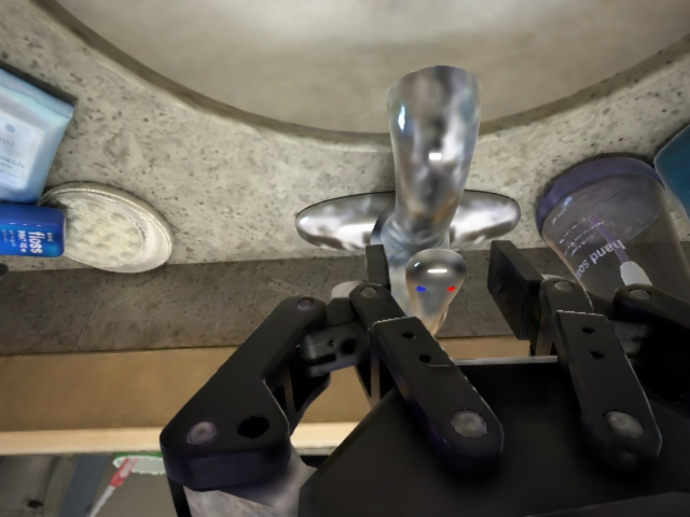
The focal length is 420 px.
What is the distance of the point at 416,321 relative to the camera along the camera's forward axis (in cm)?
10.1

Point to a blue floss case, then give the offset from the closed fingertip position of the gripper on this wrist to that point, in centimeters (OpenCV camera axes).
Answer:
(31, 222), offset (-23.5, -2.5, 9.8)

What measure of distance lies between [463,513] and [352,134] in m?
0.24

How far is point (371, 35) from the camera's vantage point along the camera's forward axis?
0.34 metres

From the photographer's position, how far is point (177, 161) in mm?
274

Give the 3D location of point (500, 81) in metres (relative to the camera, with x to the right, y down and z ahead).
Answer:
(0.116, -0.132, 0.316)

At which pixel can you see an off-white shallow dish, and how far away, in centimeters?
(111, 221), 30.3 centimeters

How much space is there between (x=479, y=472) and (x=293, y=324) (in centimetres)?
5.7

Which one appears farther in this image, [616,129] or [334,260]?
[334,260]

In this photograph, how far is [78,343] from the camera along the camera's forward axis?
0.31 metres

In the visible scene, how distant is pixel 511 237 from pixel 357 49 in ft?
0.65

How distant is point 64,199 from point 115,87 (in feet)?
0.32

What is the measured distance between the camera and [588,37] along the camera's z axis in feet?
0.96

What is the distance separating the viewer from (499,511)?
2.50 inches

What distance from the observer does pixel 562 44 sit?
30.3 centimetres

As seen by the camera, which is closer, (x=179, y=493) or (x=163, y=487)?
(x=179, y=493)

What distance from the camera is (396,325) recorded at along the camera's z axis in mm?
100

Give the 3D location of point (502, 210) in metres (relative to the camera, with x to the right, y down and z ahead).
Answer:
(0.109, -0.033, 0.293)
